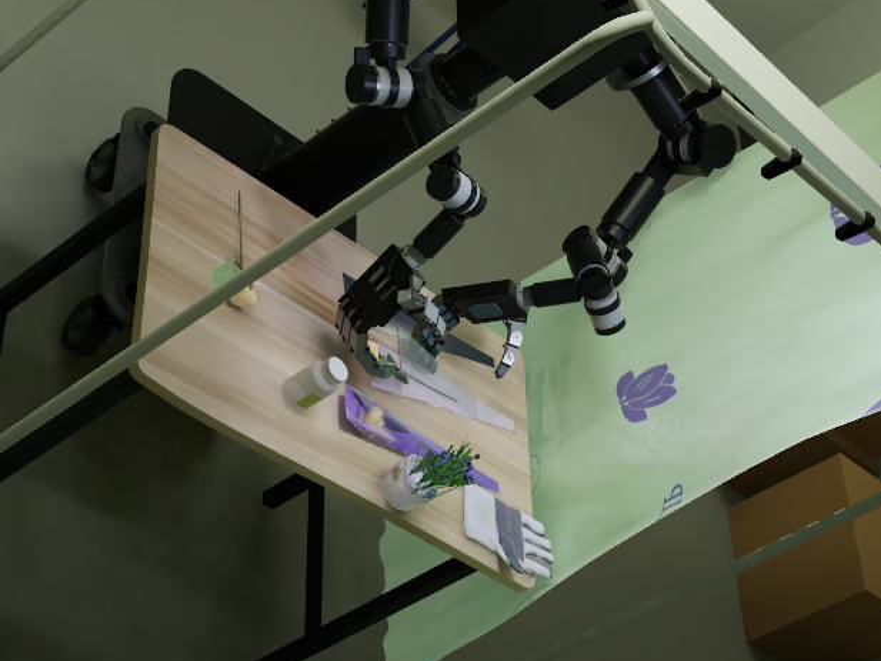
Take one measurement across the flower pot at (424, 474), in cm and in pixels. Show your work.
Real span ≈ 17.9 cm
Edges: (382, 490), (468, 455)
Apparent span = √((468 - 382)² + (490 - 455)²) = 93 px
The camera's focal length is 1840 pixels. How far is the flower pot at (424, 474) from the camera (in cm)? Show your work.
Distance from the camera = focal length · real span / apparent span = 1840 · 17.9 / 93 = 354.2 cm
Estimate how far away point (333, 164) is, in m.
3.921
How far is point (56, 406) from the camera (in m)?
2.924
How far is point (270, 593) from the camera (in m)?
4.164
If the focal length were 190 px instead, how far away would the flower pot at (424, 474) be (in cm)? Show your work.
Distance from the camera = focal length · real span / apparent span = 190 · 17.9 / 93 = 36.6 cm
